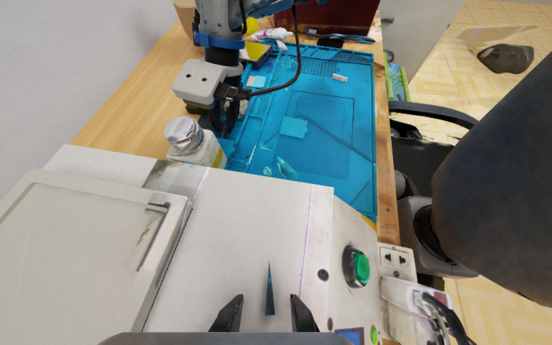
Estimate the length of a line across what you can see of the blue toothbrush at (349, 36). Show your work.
Physical span ≈ 18.8 cm
Edge pixels: (305, 32), (374, 39)
Span in the image = sqrt((374 - 305)^2 + (39 - 32)^2) = 69 px
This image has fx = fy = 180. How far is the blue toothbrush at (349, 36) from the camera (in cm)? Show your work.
Depth = focal length * physical span / span in the image = 180 * 18.8 / 69 = 49.0 cm
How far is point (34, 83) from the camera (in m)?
0.295
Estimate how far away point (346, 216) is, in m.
0.195
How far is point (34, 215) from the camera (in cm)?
14.5
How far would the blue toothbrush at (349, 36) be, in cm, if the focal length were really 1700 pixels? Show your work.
Depth = focal length * physical span / span in the image = 1700 * 18.8 / 69 = 463.2 cm
